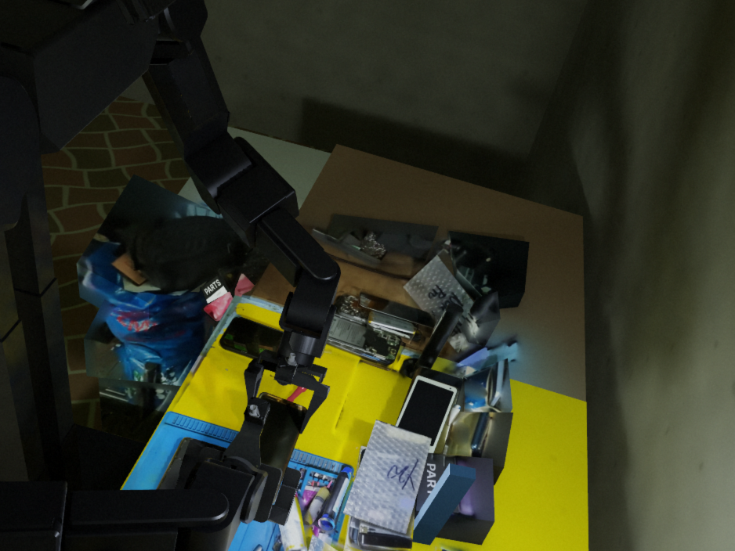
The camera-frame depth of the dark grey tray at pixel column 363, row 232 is 161.6 centimetres.
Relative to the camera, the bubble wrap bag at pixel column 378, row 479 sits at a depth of 107.0 centimetres.
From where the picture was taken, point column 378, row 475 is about 107.6 centimetres away.
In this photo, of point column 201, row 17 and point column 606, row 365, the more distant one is point column 606, row 365.
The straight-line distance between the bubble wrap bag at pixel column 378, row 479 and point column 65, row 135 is 64.8 centimetres.
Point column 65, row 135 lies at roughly 70.8 centimetres from the camera.
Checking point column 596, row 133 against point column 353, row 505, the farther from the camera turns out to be point column 596, row 133.
